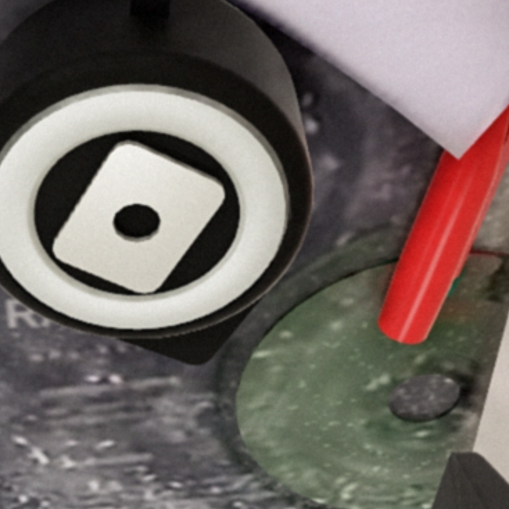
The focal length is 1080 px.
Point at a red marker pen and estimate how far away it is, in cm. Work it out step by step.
Location: (462, 201)
Edges: (421, 206), (478, 231)
Apparent span = sqrt((478 - 421)^2 + (231 - 206)^2) = 62 px
True span ≈ 1.2 cm
Depth = focal length * true span / apparent span = 1080 * 1.2 / 62 = 20.9 cm
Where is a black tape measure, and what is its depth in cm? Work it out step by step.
Location: (122, 208)
Edges: (34, 11), (313, 177)
Apparent span = sqrt((313 - 34)^2 + (177 - 11)^2) = 325 px
True span ≈ 5.2 cm
Depth = focal length * true span / apparent span = 1080 * 5.2 / 325 = 17.3 cm
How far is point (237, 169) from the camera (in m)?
0.169
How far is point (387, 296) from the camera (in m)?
0.217
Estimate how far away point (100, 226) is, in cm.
17.6
